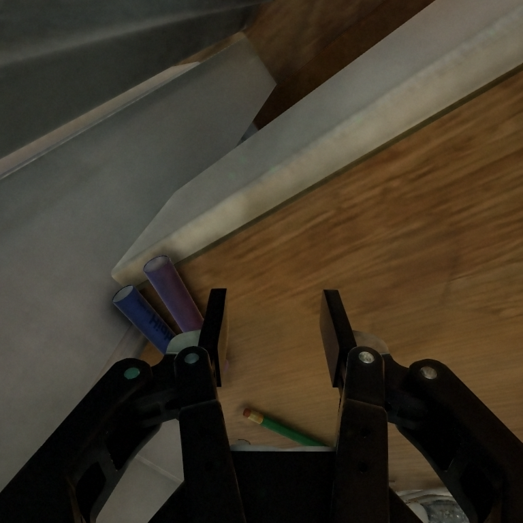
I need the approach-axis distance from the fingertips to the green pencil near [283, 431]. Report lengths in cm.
8.2
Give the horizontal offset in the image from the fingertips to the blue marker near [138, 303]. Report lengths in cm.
9.6 left
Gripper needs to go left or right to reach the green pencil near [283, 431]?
right
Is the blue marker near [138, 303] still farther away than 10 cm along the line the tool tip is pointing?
no
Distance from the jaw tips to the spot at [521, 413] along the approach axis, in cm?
4.1
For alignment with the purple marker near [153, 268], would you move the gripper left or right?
left
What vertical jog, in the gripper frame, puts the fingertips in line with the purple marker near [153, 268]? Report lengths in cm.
2.0 down
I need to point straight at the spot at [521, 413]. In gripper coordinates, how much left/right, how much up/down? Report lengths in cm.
19.6 right, then 13.9 down
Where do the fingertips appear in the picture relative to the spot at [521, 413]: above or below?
above
